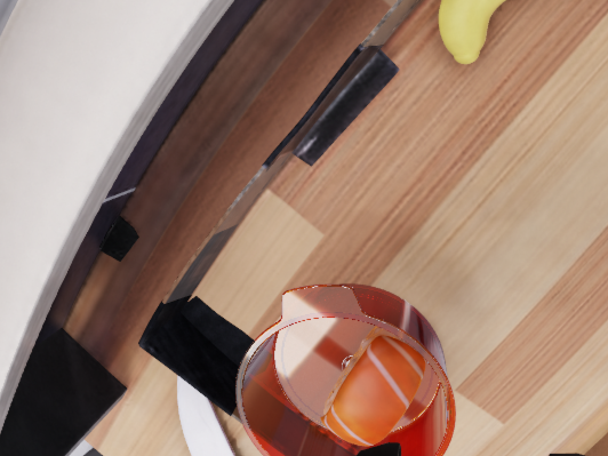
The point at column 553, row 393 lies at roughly 23 centimetres from the camera.
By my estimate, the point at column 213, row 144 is 23 centimetres from the camera.
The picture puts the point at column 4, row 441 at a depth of 20 centimetres.
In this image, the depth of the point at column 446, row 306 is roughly 23 centimetres.
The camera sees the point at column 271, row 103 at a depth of 22 centimetres.
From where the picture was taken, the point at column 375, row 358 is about 21 centimetres away.
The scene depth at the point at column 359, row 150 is 22 centimetres.
